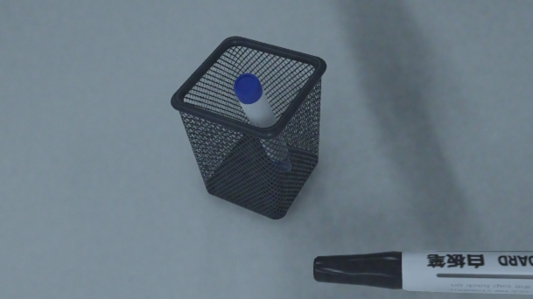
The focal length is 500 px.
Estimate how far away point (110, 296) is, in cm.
34.3
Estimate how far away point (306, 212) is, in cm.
37.0
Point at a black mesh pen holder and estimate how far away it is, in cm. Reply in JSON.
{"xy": [246, 159], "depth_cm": 32.2}
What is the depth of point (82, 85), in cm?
48.5
